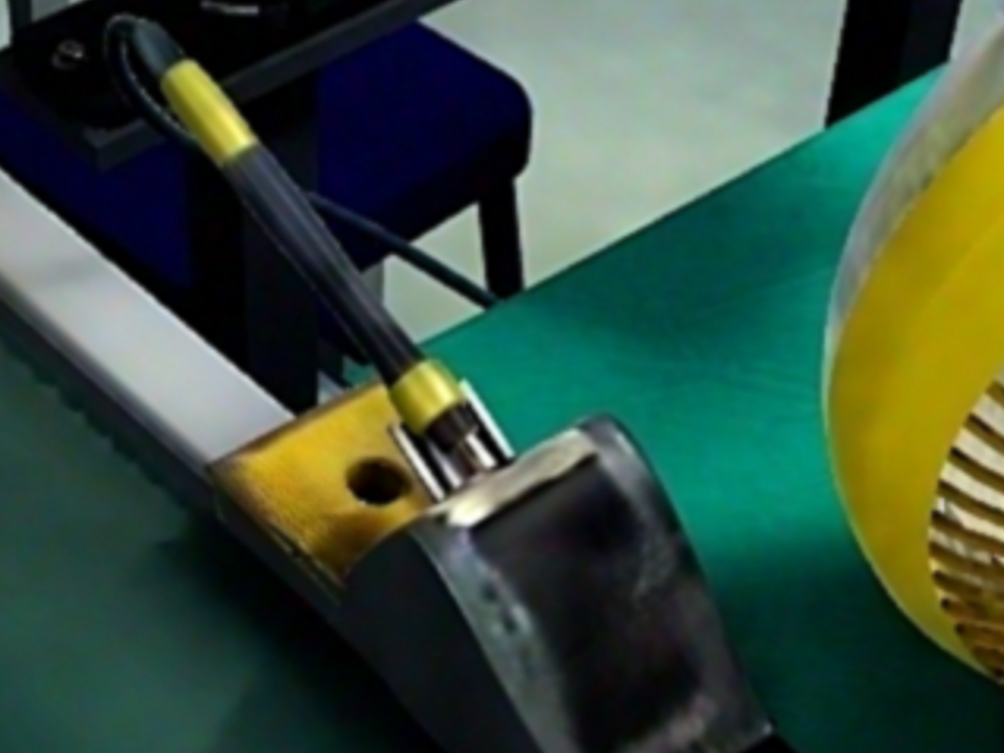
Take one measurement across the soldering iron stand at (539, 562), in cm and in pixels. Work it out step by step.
True size ≈ 10.4 cm
Edges: (400, 700), (647, 457)
Size in pixels = √((647 - 400)² + (700 - 457)²) = 346 px
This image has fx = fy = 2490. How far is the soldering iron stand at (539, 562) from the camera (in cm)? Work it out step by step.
Distance = focal length × true size / size in pixels = 2490 × 10.4 / 346 = 74.8 cm
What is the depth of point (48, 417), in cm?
88.5
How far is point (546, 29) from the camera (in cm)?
229.5
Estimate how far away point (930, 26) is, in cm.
133.1
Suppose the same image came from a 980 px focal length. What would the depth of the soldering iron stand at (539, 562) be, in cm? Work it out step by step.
Distance = focal length × true size / size in pixels = 980 × 10.4 / 346 = 29.5 cm
